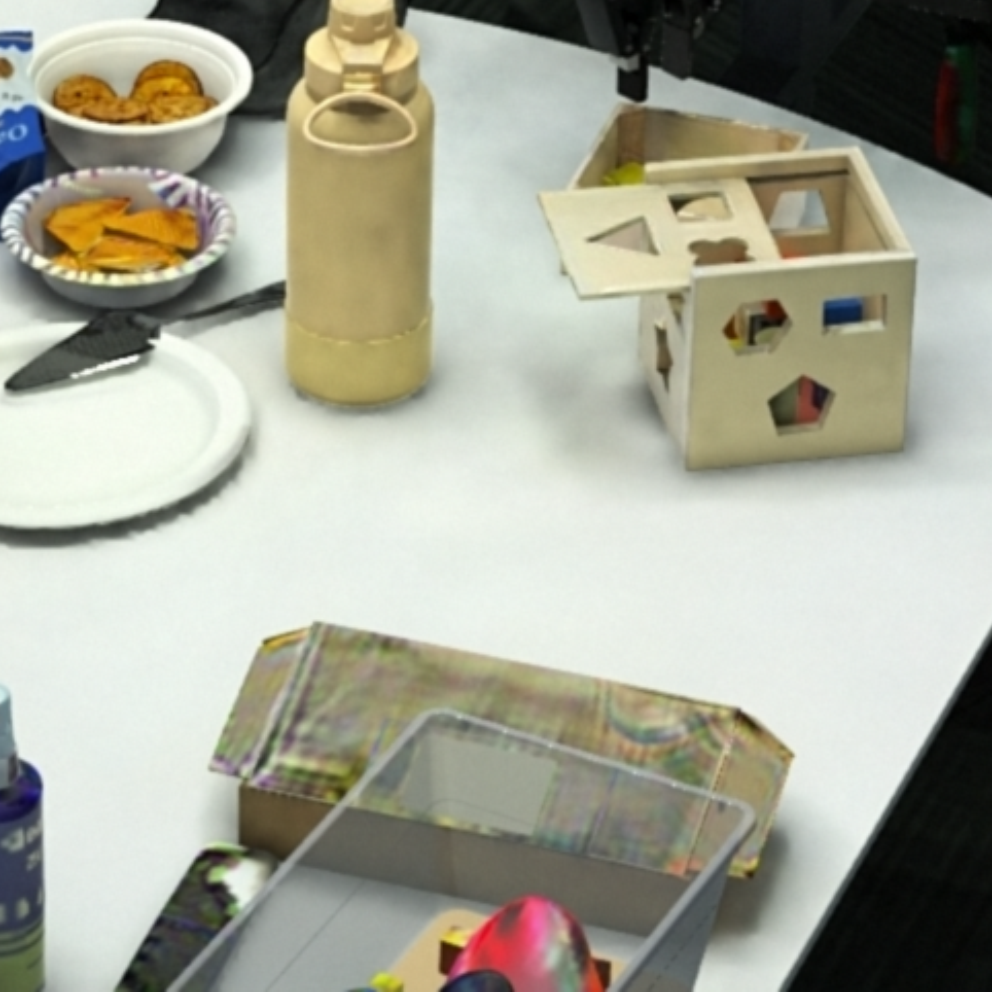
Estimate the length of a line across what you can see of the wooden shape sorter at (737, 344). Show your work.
True size ≈ 19.6 cm
Edge pixels: (720, 156), (749, 464)
Apparent size = √((749 - 720)² + (464 - 156)²) = 309 px
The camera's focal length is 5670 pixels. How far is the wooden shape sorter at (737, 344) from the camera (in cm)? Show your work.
Distance = focal length × true size / apparent size = 5670 × 19.6 / 309 = 359.7 cm
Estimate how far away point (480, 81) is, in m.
3.916
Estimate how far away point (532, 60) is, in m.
3.944
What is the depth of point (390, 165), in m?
3.460
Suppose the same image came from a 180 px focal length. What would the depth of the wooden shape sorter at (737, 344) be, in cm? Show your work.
Distance = focal length × true size / apparent size = 180 × 19.6 / 309 = 11.4 cm
